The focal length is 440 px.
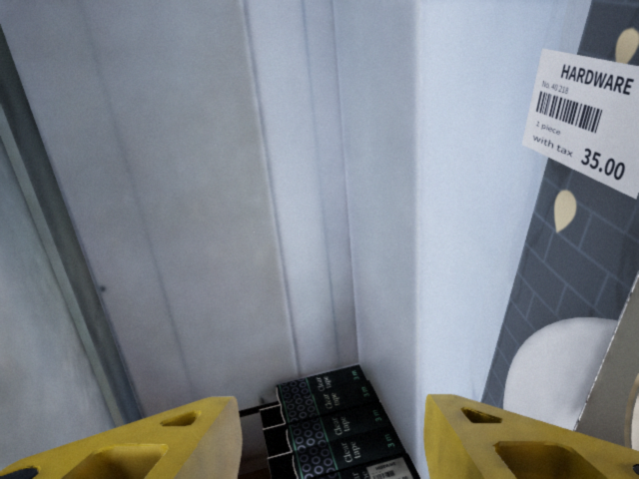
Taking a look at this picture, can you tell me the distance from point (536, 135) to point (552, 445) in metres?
0.09

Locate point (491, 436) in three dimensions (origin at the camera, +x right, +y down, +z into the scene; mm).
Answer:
(26, 30, 67)

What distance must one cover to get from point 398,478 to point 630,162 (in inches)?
17.42

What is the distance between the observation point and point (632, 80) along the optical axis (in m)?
0.09

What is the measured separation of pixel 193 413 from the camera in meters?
0.08

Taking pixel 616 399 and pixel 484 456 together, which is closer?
pixel 484 456

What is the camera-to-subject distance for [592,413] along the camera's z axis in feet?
0.37

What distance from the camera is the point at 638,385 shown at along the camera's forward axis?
99mm

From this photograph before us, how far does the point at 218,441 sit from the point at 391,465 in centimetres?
45.1

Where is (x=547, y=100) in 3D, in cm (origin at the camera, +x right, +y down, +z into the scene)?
(6.0, -3.7, 11.8)

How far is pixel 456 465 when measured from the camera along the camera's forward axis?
6.9 centimetres

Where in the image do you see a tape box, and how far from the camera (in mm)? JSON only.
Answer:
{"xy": [374, 413], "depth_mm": 538}

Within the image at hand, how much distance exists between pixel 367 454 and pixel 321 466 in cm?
5.2

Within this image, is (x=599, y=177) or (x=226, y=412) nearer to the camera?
(x=226, y=412)

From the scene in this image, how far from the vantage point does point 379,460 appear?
0.47 m

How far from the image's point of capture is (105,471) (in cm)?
6.8

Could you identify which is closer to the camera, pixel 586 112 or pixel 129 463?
pixel 129 463

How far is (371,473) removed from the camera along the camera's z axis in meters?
0.46
